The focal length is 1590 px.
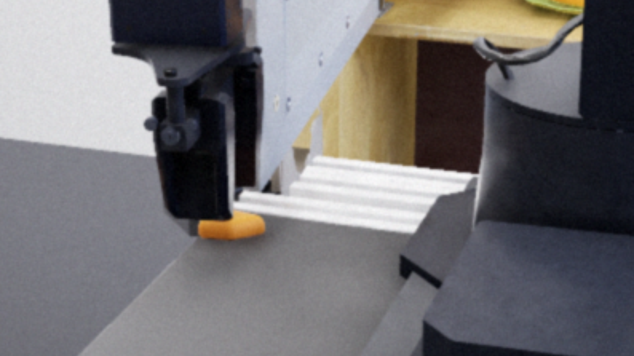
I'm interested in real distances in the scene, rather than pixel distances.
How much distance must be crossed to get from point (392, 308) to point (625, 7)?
133 mm

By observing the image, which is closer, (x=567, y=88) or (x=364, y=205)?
(x=567, y=88)

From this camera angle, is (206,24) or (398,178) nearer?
(206,24)

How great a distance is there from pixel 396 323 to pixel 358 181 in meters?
0.15

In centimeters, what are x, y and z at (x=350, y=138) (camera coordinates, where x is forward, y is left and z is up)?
(101.7, -2.1, 2.5)

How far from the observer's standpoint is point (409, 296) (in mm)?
579

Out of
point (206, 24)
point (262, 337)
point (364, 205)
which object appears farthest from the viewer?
point (364, 205)

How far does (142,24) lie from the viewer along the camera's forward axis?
60.8 centimetres

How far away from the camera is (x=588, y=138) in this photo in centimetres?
54.8

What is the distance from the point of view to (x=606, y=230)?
0.56 meters

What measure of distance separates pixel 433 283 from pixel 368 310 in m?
0.03

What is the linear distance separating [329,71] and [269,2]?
0.15 m

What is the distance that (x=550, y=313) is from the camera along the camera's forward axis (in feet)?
1.61

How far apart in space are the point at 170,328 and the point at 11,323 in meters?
2.01

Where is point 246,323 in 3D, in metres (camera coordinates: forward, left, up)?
(0.571, 0.025, -0.052)

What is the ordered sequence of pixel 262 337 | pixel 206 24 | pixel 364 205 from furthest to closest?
pixel 364 205
pixel 206 24
pixel 262 337

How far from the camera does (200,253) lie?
0.63m

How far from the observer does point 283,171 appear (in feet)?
2.66

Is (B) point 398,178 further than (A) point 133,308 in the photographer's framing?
Yes

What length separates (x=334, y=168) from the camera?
0.72 metres

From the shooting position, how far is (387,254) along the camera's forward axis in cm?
62.8

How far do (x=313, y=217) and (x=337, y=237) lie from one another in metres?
0.02

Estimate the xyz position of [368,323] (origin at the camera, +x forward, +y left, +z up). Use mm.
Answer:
(572, -18, -52)
